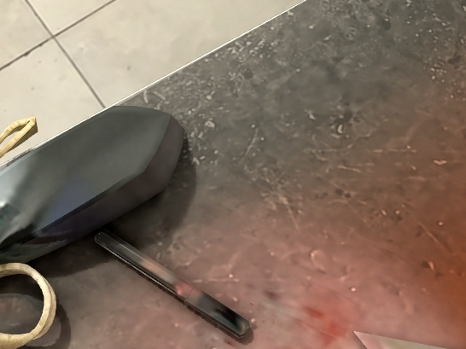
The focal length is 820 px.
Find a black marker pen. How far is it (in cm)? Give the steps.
Location: (133, 255)
Edge pixels: (97, 232), (247, 331)
Apparent size = sqrt((247 - 97)^2 + (331 - 232)^2) = 180 px
Real size ≈ 13.1 cm
Depth = focal length * real size / apparent size = 820 * 13.1 / 180 = 59.7 cm
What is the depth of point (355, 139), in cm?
66.0
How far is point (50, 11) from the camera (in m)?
1.872
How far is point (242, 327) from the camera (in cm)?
59.7
